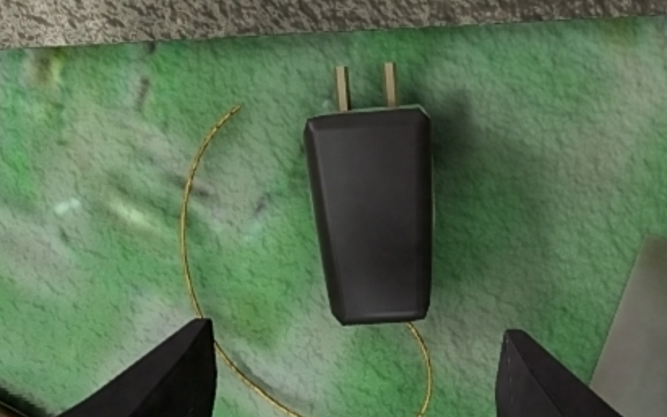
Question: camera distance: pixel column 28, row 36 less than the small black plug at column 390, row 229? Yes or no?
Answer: No.

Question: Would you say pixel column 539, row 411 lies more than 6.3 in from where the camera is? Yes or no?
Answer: No.

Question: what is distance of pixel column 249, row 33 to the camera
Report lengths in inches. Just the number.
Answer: 6.3

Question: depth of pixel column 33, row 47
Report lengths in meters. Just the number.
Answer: 0.166

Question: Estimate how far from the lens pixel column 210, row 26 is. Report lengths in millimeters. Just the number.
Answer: 160

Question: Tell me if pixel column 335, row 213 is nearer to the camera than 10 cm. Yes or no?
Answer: No.

